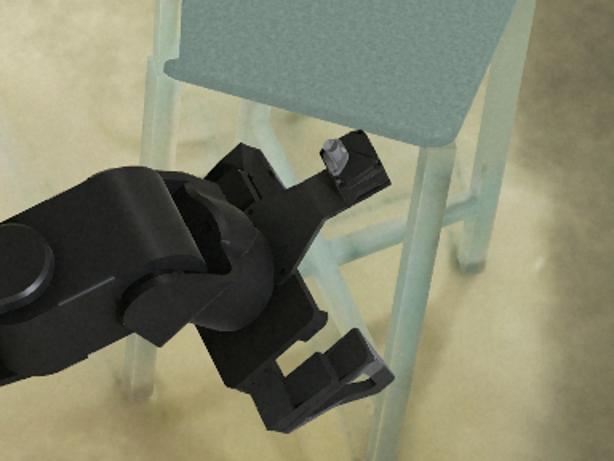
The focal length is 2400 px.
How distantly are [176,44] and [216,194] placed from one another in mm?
664

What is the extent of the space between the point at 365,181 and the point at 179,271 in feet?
0.36

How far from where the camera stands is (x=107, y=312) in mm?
1159

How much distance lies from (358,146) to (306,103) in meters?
0.68

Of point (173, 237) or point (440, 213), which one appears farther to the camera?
point (440, 213)

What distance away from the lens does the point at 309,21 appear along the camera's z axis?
75.45 inches

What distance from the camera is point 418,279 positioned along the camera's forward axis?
78.74 inches

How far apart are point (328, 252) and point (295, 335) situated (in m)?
1.04

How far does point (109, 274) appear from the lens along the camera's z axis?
1138 millimetres

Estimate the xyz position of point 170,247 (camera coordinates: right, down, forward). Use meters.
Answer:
(-0.065, 0.008, 1.146)

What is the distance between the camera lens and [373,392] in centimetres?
128.8

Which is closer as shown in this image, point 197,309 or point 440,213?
point 197,309

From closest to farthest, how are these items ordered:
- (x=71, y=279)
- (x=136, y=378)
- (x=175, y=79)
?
(x=71, y=279) → (x=175, y=79) → (x=136, y=378)

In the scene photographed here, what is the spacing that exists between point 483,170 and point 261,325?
105.4cm

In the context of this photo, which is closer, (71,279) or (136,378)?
(71,279)

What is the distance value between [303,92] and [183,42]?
0.344 feet

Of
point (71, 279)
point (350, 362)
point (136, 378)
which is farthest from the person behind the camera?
point (136, 378)

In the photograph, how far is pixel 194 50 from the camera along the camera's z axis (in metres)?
1.89

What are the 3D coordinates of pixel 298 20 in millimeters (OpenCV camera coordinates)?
(-7, -168, 1917)

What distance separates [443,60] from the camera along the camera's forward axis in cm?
190.4

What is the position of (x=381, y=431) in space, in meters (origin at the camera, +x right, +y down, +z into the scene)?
(0.067, 0.182, 2.175)

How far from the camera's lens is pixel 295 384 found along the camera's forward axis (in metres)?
1.23

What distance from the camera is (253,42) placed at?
6.232 ft
